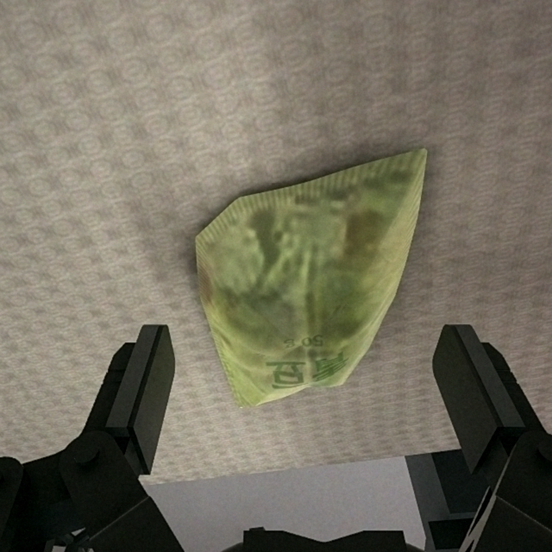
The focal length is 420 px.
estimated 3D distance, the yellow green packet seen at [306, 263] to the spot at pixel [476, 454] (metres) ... 0.07
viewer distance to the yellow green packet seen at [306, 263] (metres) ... 0.13
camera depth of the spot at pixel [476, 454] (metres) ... 0.11
